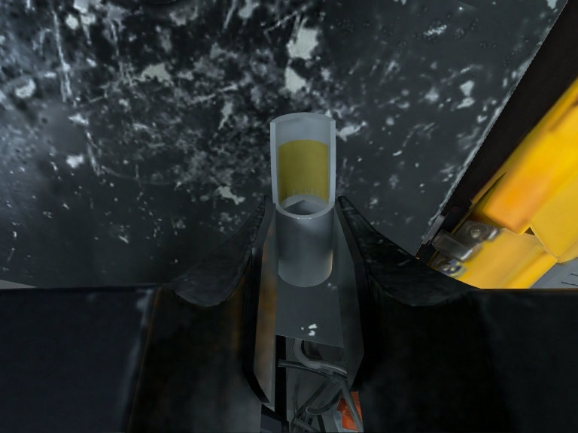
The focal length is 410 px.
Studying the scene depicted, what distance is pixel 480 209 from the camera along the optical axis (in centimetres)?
26.1

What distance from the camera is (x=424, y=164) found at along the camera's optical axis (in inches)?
8.65

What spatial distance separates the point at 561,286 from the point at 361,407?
0.236 metres

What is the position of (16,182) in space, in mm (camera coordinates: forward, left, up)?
(221, 148, 19)

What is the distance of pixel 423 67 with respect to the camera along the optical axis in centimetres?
19.2

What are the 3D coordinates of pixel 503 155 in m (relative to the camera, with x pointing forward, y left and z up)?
(0.264, -0.139, 0.039)

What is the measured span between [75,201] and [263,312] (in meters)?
0.175

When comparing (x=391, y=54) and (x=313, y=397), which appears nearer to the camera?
(x=391, y=54)

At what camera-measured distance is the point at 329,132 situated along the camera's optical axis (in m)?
0.128

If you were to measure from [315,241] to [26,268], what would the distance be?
0.210 m

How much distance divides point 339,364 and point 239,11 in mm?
408

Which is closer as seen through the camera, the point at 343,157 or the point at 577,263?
the point at 343,157

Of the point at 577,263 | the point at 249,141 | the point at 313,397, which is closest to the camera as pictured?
the point at 249,141

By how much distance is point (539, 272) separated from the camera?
0.261 meters

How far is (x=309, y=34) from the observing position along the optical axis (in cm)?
18.4

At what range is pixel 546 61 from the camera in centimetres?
27.2

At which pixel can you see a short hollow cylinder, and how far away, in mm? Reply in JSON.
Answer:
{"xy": [314, 141], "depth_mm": 134}

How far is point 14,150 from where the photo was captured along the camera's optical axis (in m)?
0.212
